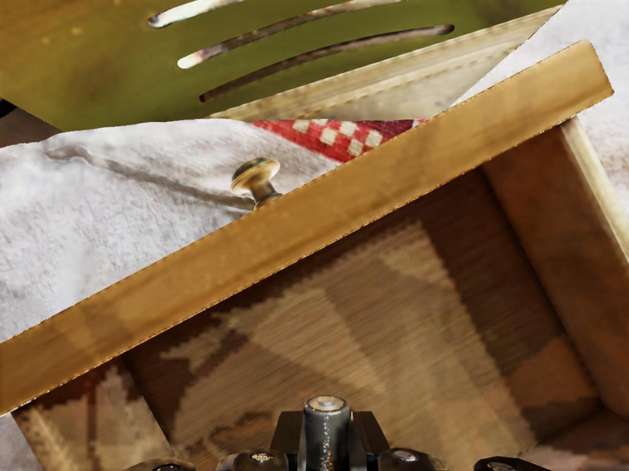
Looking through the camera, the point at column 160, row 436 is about 18.1 cm away.
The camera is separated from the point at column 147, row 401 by 18.4 cm.
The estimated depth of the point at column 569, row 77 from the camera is 12.1 cm.
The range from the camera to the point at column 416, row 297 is 18.6 cm.
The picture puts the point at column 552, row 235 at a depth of 16.0 cm.
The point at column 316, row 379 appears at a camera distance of 18.6 cm.
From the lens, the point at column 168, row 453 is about 18.1 cm away.
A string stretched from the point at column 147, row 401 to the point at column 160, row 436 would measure 1.6 cm.
